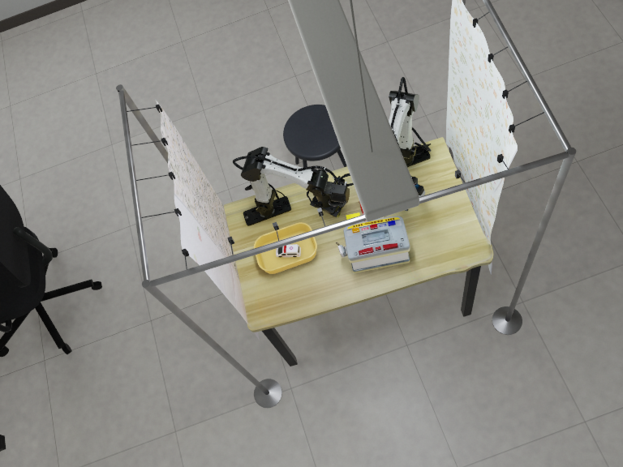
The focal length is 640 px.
I need to know: is the toy garage at (x=375, y=249) over 20 feet from the camera? -> no
Say how far pixel (x=316, y=282) is from pixel (x=377, y=202). -> 4.9 feet
Which has the larger depth value, pixel (x=331, y=144) or pixel (x=294, y=216)? -> pixel (x=331, y=144)
Tell me the distance from the camera to pixel (x=337, y=254). -> 8.4 feet
Could you figure out which of pixel (x=377, y=202) and pixel (x=316, y=282) is farther away? -> pixel (x=316, y=282)
